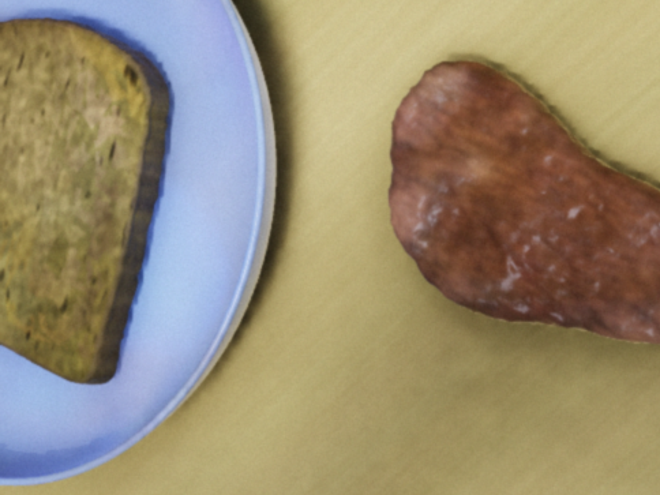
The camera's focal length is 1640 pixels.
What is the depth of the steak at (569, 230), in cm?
50.4
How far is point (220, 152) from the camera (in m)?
0.561
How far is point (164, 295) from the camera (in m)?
0.569
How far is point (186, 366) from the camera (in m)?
0.556
